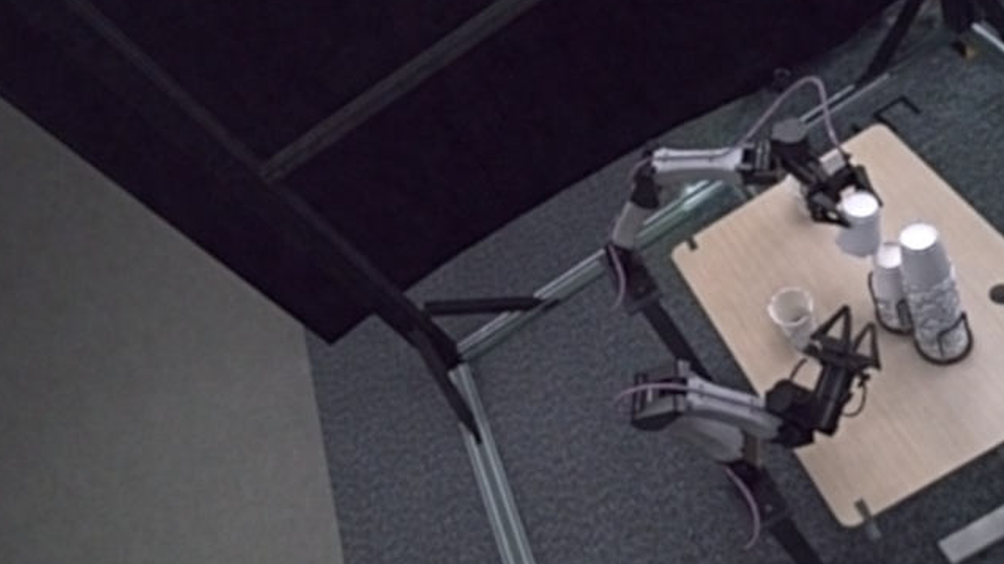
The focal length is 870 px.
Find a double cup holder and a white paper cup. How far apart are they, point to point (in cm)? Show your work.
Double cup holder: at (971, 339), depth: about 172.3 cm
White paper cup: at (861, 240), depth: about 158.8 cm
Gap in the image plane: about 32.9 cm
Depth gap = 172.3 - 158.8 = 13.5 cm
Straight-line distance = sqrt(gap in the image plane^2 + depth gap^2) = sqrt(32.9^2 + 13.5^2) = 35.6 cm
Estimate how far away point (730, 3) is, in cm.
304.3
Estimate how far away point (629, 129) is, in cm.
337.4
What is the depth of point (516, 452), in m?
2.915
